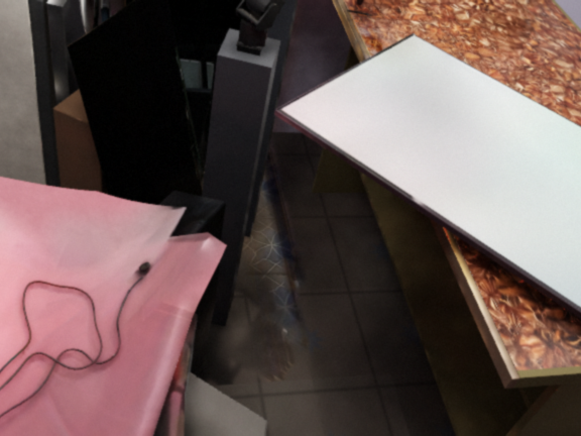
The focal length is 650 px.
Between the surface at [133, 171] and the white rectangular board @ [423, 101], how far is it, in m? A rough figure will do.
~1.1 meters
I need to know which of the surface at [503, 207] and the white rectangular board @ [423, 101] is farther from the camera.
The white rectangular board @ [423, 101]
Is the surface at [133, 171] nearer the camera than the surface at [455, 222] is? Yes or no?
No
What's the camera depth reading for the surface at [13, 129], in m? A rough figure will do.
~2.5 meters
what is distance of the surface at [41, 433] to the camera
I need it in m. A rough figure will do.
~1.2 meters
